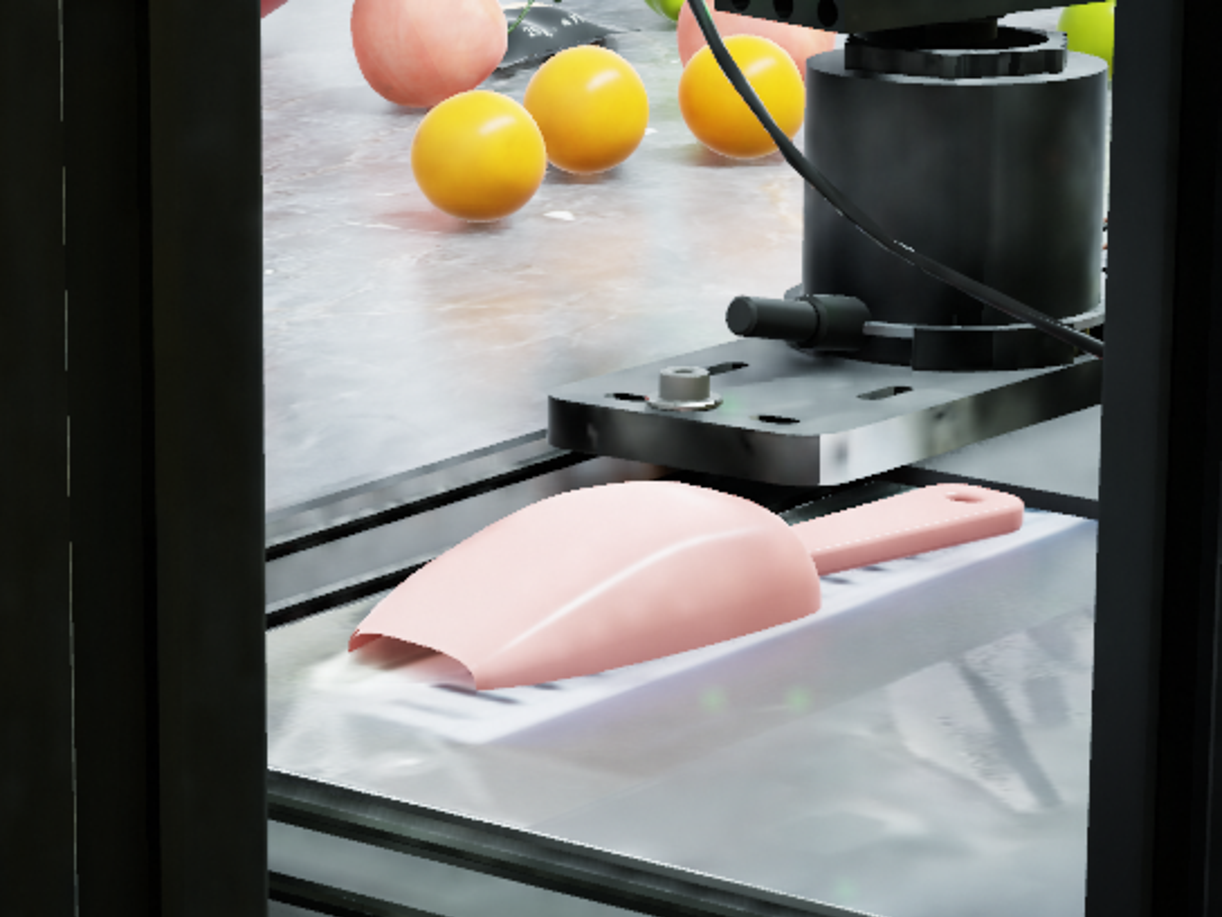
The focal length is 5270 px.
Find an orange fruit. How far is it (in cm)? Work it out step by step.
Position in the image: (477, 140)
Opposite edges: (411, 156), (545, 156)
Size in the image = 545 - 411 = 134 px
Actual size: about 3.3 cm
Distance from the camera = focal length * actual size / size in the image = 5270 * 3.3 / 134 = 129.8 cm
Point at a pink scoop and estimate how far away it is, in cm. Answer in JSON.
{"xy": [600, 560], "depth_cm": 91.4}
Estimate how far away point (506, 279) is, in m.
1.242
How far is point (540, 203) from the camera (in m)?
1.332
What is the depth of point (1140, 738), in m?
0.717
